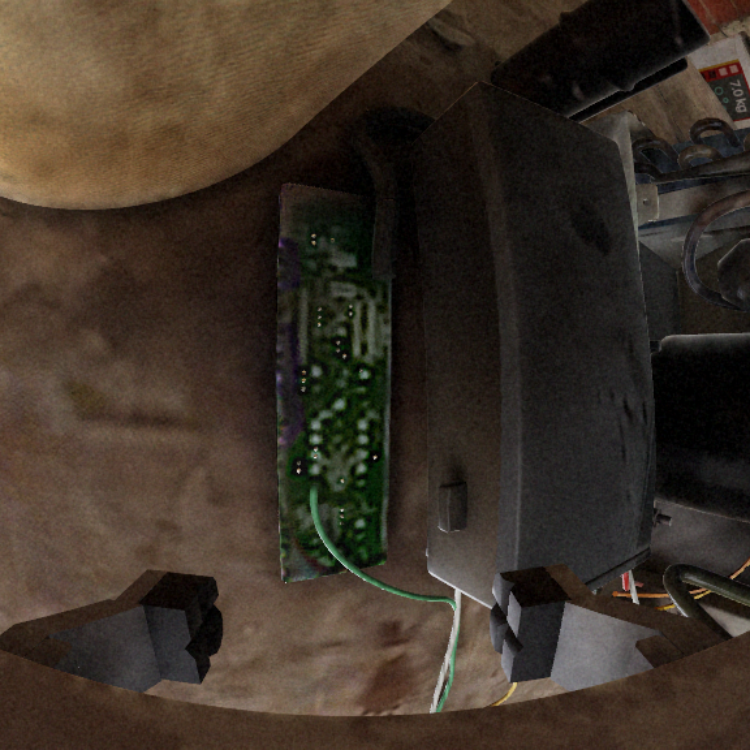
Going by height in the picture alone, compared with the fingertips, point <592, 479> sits higher.
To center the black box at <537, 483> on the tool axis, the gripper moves 5.1cm to the right and 1.6cm up.
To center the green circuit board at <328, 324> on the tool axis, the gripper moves 1.0cm to the left and 6.2cm up.
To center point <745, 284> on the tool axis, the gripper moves 18.2cm to the right and 8.8cm up.
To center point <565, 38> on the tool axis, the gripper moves 8.9cm to the right and 18.9cm up.
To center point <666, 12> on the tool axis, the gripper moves 12.0cm to the right and 18.7cm up.
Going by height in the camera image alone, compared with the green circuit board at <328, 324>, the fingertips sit lower.
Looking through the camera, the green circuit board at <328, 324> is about 14.7cm away.
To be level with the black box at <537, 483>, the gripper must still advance 3.6cm.
